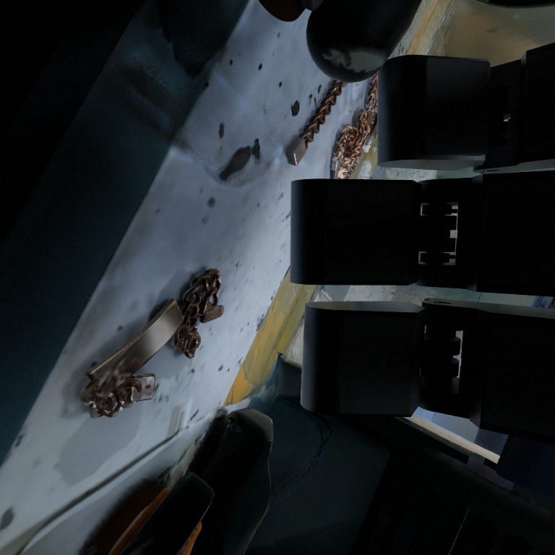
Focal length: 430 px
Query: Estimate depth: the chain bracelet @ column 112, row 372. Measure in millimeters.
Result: Roughly 145 mm from the viewpoint.
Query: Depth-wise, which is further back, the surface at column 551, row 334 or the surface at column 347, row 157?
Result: The surface at column 347, row 157 is further away.
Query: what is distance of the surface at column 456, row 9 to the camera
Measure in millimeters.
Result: About 377 mm from the camera.
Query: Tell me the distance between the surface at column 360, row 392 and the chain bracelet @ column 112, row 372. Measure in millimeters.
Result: Approximately 85 mm.
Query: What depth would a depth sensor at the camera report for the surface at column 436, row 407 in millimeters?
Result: It's roughly 123 mm from the lens.
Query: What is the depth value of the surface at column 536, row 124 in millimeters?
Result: Its depth is about 119 mm.
